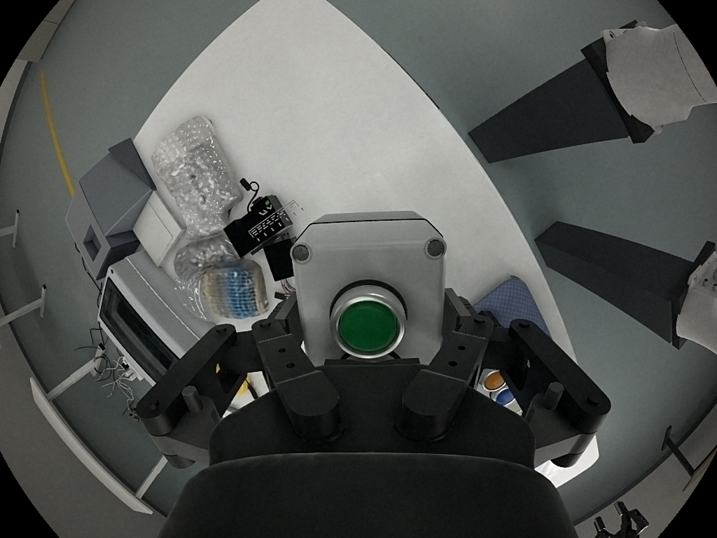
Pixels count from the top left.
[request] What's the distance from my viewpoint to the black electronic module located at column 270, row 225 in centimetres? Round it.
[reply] 29 cm
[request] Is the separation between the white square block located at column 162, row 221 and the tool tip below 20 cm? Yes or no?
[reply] no
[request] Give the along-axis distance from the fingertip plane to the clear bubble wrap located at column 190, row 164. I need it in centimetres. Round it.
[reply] 16 cm
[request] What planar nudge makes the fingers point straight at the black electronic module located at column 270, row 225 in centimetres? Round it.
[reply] left 11 cm, up 2 cm
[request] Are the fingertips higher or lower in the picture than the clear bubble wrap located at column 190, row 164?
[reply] lower
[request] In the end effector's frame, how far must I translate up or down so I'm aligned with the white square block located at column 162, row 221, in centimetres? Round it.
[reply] up 3 cm
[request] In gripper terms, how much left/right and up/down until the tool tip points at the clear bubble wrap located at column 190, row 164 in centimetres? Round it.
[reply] left 23 cm, up 11 cm
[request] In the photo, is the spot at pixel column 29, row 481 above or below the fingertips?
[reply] below
